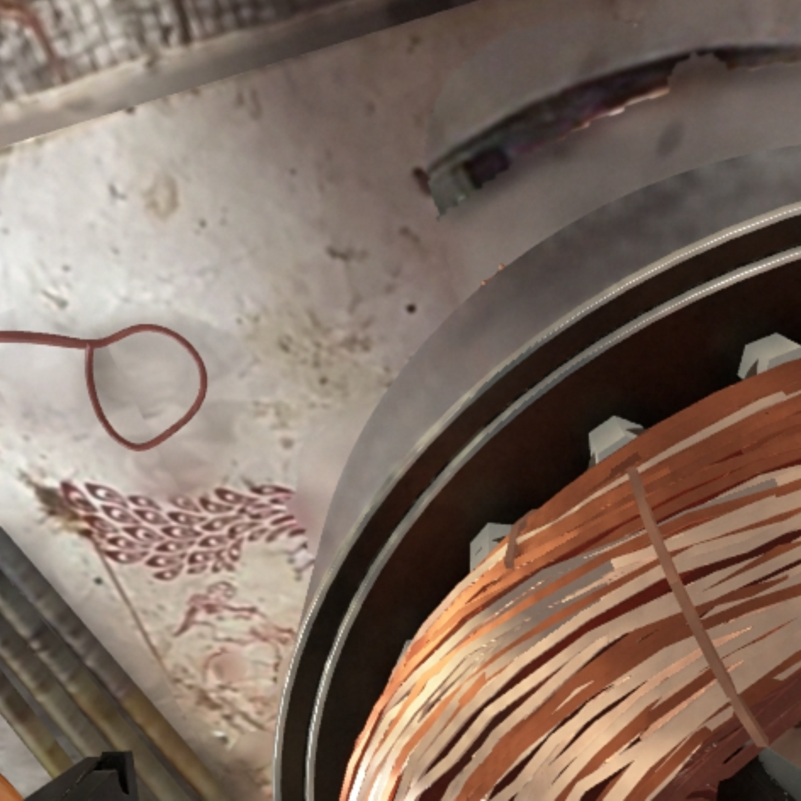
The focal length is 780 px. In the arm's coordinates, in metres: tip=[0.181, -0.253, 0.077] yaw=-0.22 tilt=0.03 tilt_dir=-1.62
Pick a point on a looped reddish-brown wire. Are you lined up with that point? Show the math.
Looped reddish-brown wire: pixel (9, 338)
Where the gripper would land: (425, 669)
Offset right in the image ≈ -0.062 m
Offset up in the image ≈ 0.043 m
Image right, in the arm's axes = (cos(yaw), sin(yaw)) = (cos(-0.22), sin(-0.22)) = (0.976, -0.218)
Image up, in the arm's axes = (-sin(yaw), cos(yaw)) = (0.218, 0.976)
Move = offset right × image right + offset up × image up = -0.062 × (0.976, -0.218) + 0.043 × (0.218, 0.976) = (-0.051, 0.055) m
Target = tip + move = (0.181, -0.253) + (-0.051, 0.055) = (0.130, -0.198) m
Distance to move = √((-0.051)² + 0.055²) = 0.075 m
Lined up (within 0.02 m)? 0.075 ≥ 0.02, so no
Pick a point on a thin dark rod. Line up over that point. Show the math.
Thin dark rod: pixel (109, 716)
Where the gripper would land: (425, 669)
Offset right in the image ≈ -0.058 m
Offset up in the image ≈ -0.029 m
Image right, in the arm's axes = (cos(yaw), sin(yaw)) = (cos(-0.22), sin(-0.22)) = (0.976, -0.218)
Image up, in the arm's axes = (-sin(yaw), cos(yaw)) = (0.218, 0.976)
Move = offset right × image right + offset up × image up = -0.058 × (0.976, -0.218) + (-0.029) × (0.218, 0.976) = (-0.063, -0.016) m
Target = tip + move = (0.181, -0.253) + (-0.063, -0.016) = (0.118, -0.269) m
Distance to move = √((-0.063)² + (-0.016)²) = 0.065 m
Lined up to begin with (within 0.02 m)? 0.065 ≥ 0.02, so no
